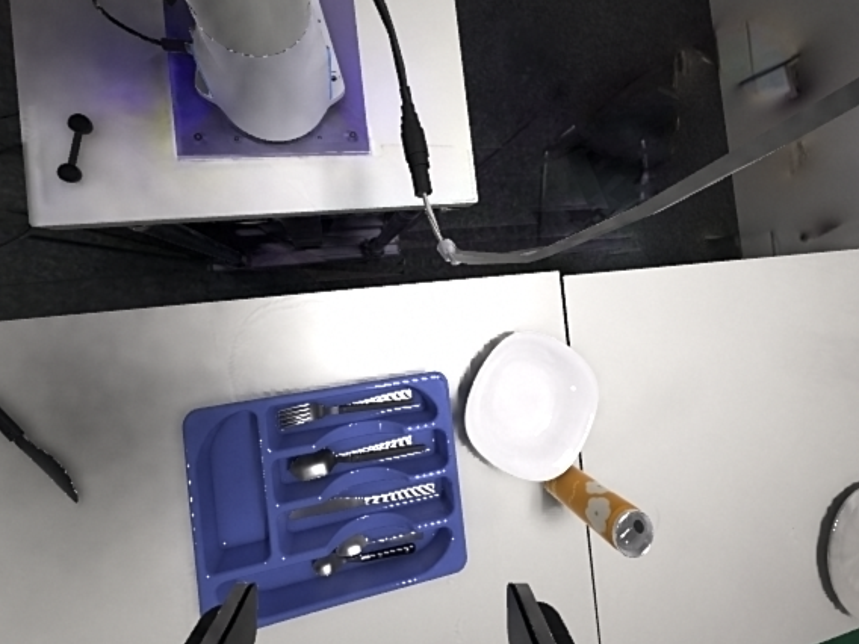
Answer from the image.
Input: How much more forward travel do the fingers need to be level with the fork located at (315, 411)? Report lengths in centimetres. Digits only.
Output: 36.1
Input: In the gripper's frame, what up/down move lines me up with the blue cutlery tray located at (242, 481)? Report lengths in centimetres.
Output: 14.7 down
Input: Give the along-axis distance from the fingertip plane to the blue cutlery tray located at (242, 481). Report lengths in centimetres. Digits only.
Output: 34.7
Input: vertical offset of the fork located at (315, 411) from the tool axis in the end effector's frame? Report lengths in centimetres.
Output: 5.7 down
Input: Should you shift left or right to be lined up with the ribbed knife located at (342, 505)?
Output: left
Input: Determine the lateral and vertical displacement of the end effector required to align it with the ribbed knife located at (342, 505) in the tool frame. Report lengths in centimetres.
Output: 7.2 left, 19.3 down
